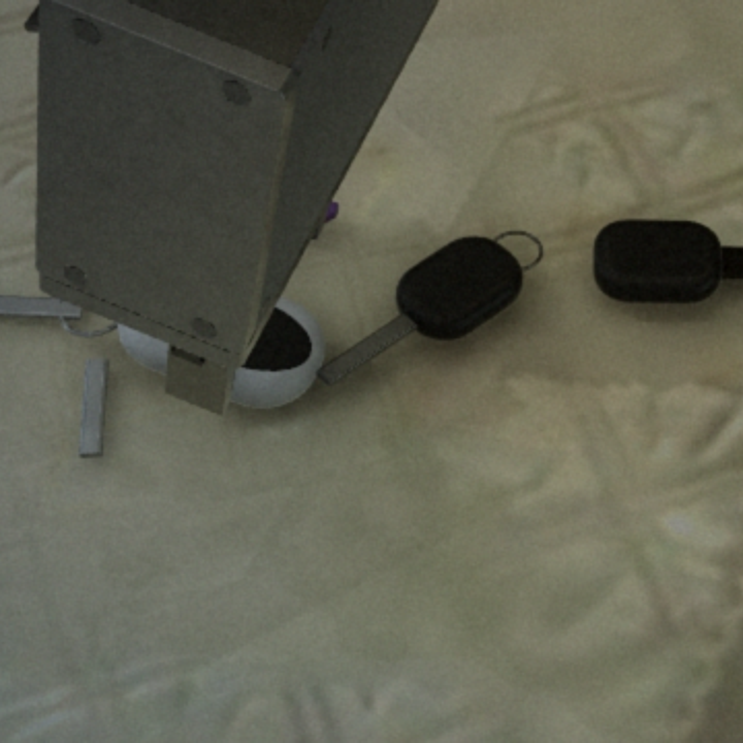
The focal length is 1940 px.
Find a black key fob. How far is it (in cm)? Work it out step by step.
Pixel: (488, 277)
Opposite edges: (404, 273), (449, 340)
Apparent size = sqrt((449 - 404)**2 + (340 - 273)**2) = 81 px
Real size ~ 2.3 cm
Depth = focal length * real size / apparent size = 1940 * 2.3 / 81 = 55.1 cm
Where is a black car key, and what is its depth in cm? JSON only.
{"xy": [675, 259], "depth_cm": 53.3}
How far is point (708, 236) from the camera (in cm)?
53.8
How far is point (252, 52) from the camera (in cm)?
31.9
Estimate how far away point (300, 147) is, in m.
0.347
